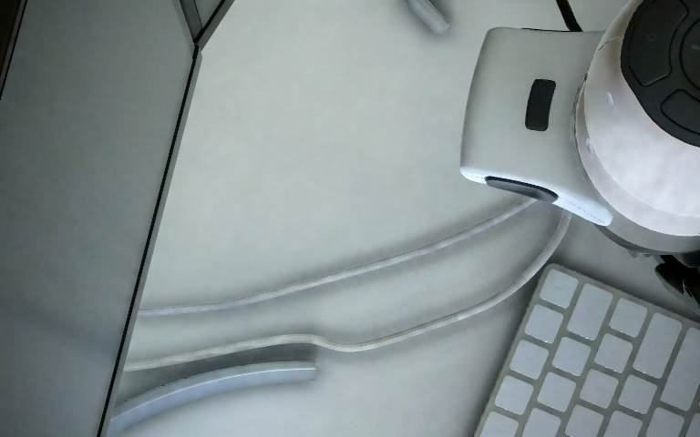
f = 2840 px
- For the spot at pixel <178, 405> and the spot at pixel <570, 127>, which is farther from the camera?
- The spot at pixel <178, 405>.
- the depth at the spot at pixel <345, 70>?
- Around 1.4 metres.
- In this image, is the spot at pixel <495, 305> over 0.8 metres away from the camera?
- Yes.
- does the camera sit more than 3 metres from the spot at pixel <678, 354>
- No.
